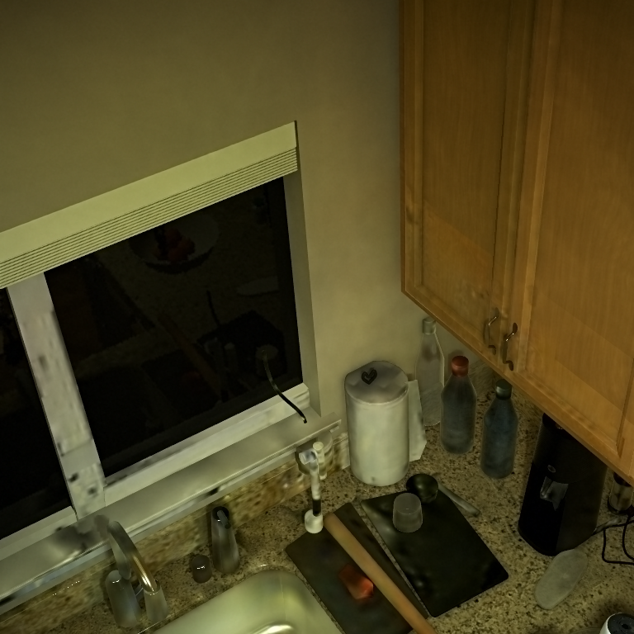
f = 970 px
Length of the straight line joining the black mat at (454, 565) and the orange-red block at (357, 591)?
A. 1.5 ft
B. 0.4 ft
C. 0.8 ft
Answer: C
I want to know how far the orange-red block at (357, 591) is from the camera.
A. 7.2 ft
B. 4.2 ft
C. 12.3 ft
D. 2.4 ft
Answer: A
Nearer to camera: pixel (570, 31), or the blue bottle at (504, 441)?
A. the blue bottle at (504, 441)
B. pixel (570, 31)
Answer: B
I'd like the distance from the camera to the paper towel roll at (399, 421).
A. 33.4 ft
B. 70.2 ft
C. 7.5 ft
D. 15.9 ft
Answer: C
Can you tell how far the black mat at (454, 565) is from the camera?
A. 16.0 ft
B. 7.3 ft
Answer: B
Is pixel (205, 247) further back in the scene than pixel (281, 436)?
A. Yes
B. No
Answer: B
Answer this for the image: pixel (131, 625) closer to the camera than pixel (242, 75)?
A. No
B. Yes
Answer: A
Can you estimate how far pixel (281, 436) is from the paper towel roll at (399, 421)?
A. 0.5 ft
B. 0.9 ft
C. 1.7 ft
Answer: B
